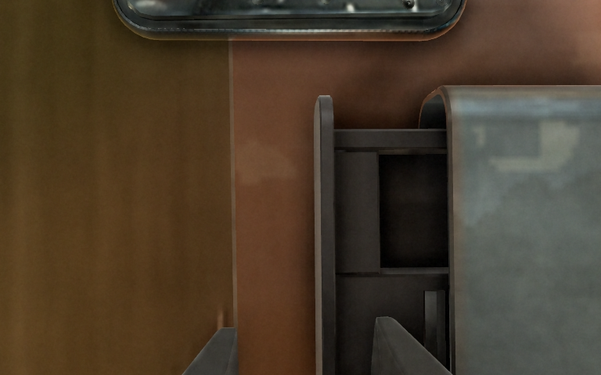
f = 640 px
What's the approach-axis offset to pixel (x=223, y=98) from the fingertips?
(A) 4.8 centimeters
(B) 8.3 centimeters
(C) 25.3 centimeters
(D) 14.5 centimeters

A

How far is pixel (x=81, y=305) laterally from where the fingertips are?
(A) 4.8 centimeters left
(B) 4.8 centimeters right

A

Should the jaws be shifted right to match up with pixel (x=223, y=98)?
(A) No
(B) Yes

A

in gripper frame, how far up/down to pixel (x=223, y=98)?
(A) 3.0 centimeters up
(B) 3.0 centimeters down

A

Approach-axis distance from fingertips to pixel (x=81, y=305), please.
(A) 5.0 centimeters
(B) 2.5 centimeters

B

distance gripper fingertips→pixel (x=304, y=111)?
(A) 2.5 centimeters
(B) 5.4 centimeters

B

